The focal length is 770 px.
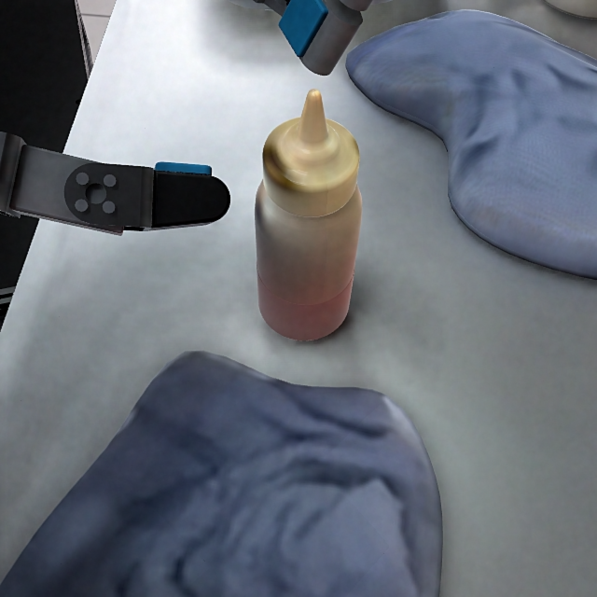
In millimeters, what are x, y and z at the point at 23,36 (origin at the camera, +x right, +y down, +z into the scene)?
(-377, -359, 1064)

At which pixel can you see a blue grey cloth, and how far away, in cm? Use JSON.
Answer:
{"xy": [542, 155], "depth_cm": 37.4}

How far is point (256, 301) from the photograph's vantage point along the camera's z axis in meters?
0.36

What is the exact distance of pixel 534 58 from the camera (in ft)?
1.32

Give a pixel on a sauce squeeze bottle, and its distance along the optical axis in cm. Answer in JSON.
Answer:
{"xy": [308, 277], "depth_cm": 30.3}

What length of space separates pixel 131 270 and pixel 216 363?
0.07m

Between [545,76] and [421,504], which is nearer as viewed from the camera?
[421,504]

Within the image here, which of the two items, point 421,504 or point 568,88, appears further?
point 568,88

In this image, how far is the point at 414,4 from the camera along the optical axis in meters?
0.47

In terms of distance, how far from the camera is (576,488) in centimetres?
32.2

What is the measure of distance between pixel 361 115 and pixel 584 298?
0.15 m

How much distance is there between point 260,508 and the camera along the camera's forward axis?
0.29 meters

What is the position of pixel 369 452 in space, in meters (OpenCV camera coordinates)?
(0.029, 0.062, 0.312)

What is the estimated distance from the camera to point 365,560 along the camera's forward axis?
0.28m

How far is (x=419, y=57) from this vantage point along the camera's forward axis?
16.26 inches

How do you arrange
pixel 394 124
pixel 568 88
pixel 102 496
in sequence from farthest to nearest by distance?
pixel 394 124 → pixel 568 88 → pixel 102 496

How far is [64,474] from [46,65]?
847 millimetres

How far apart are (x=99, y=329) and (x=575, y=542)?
224 mm

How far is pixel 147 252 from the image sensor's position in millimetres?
379
